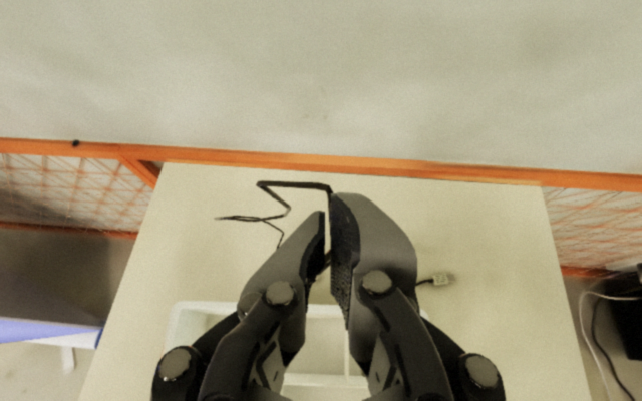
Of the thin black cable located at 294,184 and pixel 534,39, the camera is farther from pixel 534,39.
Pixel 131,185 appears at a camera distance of 894 mm.
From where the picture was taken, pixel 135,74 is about 472 mm away.
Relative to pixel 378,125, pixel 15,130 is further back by 134 mm.
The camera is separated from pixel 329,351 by 298 mm.
